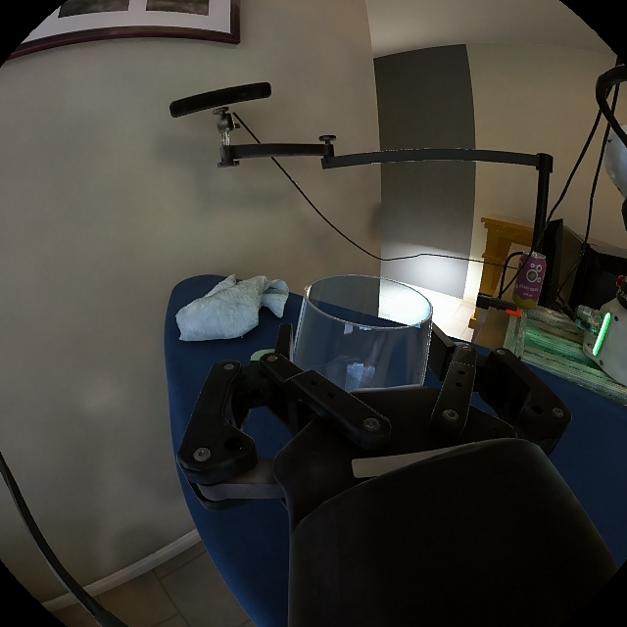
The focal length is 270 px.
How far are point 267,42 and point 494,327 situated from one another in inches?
32.96

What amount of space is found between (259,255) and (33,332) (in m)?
0.518

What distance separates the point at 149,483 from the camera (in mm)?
547

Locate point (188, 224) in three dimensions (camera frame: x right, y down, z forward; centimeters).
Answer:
(-24.6, -17.4, 48.3)

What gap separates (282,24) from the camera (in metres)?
0.417

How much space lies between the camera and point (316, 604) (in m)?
0.027

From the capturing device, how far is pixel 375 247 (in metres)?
0.979

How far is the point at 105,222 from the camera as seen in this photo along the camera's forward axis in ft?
1.190

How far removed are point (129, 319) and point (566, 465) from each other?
25.45 inches

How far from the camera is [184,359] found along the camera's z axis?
26.9 cm

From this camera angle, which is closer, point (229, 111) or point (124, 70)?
point (124, 70)

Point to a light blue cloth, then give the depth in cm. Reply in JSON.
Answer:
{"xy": [217, 310], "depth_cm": 28.4}

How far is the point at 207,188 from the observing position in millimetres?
485

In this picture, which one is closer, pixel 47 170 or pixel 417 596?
pixel 417 596

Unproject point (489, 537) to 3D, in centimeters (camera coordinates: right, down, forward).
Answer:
(2.5, 3.2, 2.4)

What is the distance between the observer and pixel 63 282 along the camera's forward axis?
33.2cm

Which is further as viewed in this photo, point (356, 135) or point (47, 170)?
point (356, 135)

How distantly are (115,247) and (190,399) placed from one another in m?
0.357
